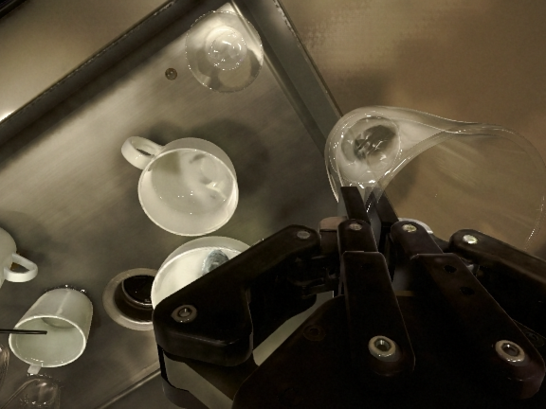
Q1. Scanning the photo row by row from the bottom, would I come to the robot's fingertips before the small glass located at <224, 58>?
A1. yes

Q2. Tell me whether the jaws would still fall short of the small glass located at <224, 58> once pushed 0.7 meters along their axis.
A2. no

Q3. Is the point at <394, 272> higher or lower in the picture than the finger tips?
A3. lower

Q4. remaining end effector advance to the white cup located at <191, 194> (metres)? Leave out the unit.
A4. 0.271

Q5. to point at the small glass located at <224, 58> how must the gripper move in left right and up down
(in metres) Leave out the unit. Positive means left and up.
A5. +0.111, +0.045

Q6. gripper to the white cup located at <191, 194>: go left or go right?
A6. left

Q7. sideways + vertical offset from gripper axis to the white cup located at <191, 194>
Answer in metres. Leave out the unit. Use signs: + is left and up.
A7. +0.162, -0.114

